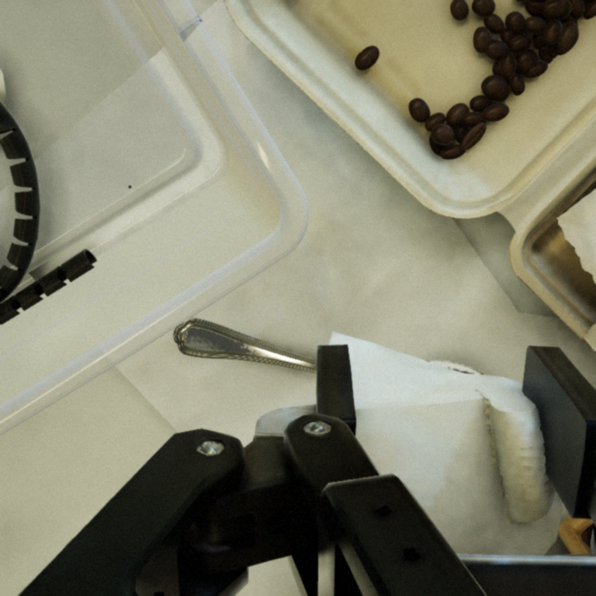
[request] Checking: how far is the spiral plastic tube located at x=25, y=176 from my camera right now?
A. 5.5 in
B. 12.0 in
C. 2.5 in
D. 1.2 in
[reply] B
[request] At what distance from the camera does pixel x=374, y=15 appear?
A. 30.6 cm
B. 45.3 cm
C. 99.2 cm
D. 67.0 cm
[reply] A
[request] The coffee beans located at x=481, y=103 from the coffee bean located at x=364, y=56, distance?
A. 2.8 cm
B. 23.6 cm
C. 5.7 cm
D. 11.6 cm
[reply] C
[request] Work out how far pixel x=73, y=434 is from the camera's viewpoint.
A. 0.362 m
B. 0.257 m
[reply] A
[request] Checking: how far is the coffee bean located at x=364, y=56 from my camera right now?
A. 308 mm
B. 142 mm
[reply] A
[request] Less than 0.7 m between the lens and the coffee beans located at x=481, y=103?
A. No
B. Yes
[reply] B
